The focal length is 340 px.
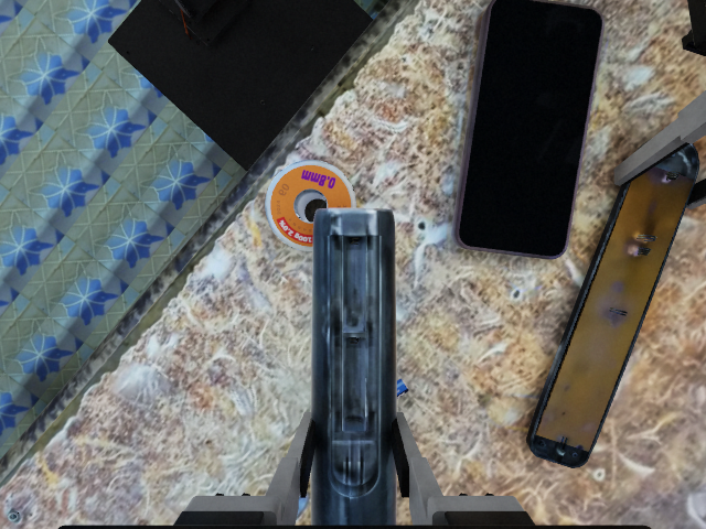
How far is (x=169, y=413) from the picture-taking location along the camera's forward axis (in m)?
0.247

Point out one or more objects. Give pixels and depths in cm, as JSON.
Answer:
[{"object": "brown circuit board", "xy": [655, 213], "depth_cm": 22.8}, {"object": "dark remote control", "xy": [345, 367], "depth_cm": 17.5}, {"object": "black phone", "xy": [541, 147], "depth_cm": 22.2}, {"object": "solder wire reel", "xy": [285, 206], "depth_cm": 19.8}]

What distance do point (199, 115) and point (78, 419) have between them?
0.826m

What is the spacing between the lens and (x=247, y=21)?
859 millimetres

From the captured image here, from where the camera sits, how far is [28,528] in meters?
0.251

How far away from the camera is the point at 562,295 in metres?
0.242

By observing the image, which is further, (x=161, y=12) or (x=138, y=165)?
(x=138, y=165)

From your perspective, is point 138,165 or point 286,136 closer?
point 286,136

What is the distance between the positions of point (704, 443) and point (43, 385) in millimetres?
1802

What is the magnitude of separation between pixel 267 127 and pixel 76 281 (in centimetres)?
99.4

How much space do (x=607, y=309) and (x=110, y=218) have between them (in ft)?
4.908

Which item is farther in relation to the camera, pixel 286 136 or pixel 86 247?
pixel 86 247

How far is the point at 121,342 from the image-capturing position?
244mm

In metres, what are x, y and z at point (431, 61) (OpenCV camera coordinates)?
(0.054, -0.139, 0.230)

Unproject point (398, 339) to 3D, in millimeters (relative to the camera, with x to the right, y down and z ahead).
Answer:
(33, 55, 244)

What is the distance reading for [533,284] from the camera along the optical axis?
0.791 ft

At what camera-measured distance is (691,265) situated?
0.786ft

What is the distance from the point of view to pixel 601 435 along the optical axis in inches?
9.81
